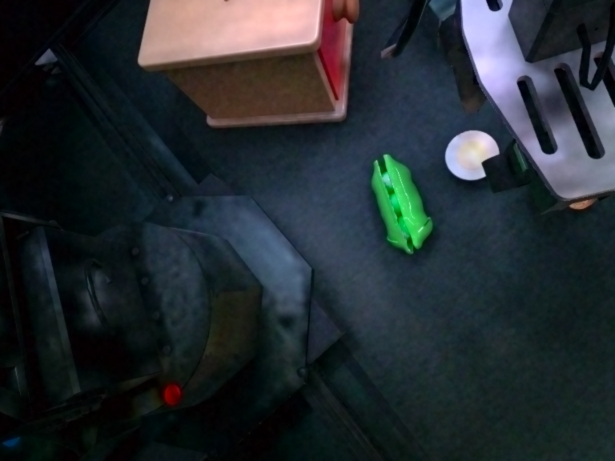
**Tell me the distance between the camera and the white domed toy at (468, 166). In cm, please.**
28.0

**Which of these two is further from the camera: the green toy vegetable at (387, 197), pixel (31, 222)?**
green toy vegetable at (387, 197)

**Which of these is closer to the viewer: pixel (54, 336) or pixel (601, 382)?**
pixel (54, 336)

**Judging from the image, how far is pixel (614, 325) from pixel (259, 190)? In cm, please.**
30.2

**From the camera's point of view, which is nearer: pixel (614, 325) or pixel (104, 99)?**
pixel (614, 325)

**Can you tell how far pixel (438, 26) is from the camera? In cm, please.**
30.2

